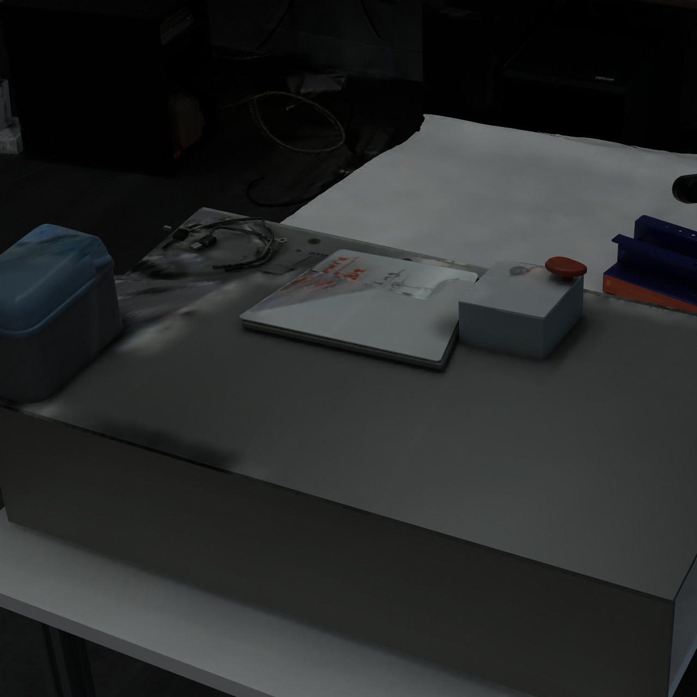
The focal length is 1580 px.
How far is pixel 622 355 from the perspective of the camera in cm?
186.7

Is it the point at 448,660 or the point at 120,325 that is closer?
the point at 448,660

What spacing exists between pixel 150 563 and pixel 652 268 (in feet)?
2.928

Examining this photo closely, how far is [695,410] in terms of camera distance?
1.770 m

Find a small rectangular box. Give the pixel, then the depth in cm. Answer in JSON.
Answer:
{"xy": [521, 310], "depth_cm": 184.8}

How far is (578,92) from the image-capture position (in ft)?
13.142

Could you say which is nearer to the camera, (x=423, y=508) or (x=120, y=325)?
(x=423, y=508)

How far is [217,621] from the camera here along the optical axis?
5.988 ft

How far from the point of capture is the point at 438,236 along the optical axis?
251.8cm

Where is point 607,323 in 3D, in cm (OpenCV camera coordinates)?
(31.6, -3.0, 192.6)

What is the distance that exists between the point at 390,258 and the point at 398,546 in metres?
0.503

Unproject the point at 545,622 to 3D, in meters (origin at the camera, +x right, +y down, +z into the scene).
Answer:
(0.201, 0.280, 1.621)

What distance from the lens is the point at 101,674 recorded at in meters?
2.986

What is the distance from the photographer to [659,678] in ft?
5.199

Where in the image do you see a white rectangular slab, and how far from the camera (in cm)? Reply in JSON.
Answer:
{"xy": [351, 288], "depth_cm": 199.6}

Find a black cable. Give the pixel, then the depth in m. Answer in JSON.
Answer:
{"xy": [184, 234], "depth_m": 2.154}

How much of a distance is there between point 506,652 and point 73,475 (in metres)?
0.557

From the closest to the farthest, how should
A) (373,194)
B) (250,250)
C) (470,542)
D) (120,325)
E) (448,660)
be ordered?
(470,542) → (448,660) → (120,325) → (250,250) → (373,194)

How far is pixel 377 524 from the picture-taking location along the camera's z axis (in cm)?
166.4

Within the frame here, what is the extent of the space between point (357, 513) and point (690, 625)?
0.414 m
